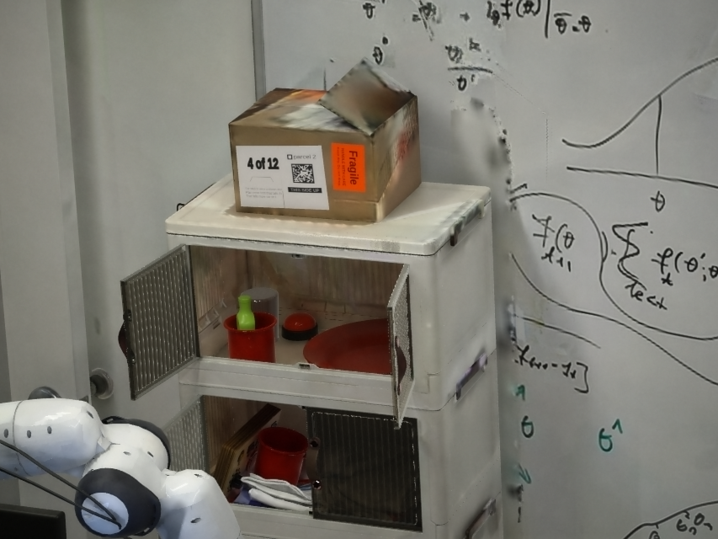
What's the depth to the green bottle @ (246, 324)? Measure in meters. 4.47
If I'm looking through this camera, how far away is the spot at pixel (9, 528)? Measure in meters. 3.48
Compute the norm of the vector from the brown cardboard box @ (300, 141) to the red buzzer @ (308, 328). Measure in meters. 0.43
